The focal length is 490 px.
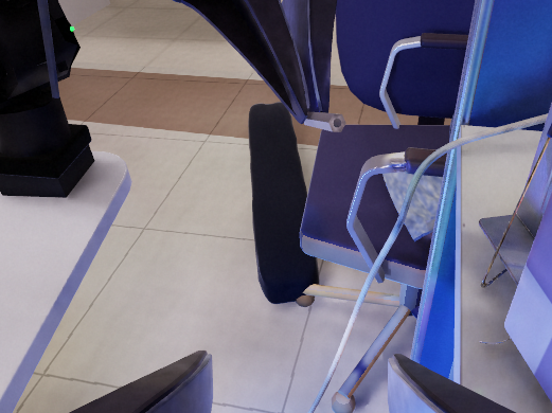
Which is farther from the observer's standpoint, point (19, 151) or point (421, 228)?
point (421, 228)

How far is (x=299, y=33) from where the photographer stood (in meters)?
0.19

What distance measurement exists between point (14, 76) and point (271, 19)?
0.27 m

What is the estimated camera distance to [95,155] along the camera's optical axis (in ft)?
1.66

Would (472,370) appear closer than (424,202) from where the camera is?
Yes

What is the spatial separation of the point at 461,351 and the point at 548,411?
55mm

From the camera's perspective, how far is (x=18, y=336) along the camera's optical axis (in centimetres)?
32.8

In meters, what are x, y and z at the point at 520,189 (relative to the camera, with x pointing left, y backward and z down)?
(-0.210, -0.411, -0.015)

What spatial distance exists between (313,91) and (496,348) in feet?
0.68

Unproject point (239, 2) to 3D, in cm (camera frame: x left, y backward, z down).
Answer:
(1.4, -20.8, -8.3)

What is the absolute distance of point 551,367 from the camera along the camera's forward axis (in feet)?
0.75

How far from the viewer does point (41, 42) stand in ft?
1.25

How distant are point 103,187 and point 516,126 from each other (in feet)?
1.25

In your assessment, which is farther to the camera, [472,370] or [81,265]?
[81,265]

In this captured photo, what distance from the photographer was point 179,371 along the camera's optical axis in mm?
90

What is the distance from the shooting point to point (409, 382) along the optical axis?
0.09m

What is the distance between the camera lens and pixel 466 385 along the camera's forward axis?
0.27 meters
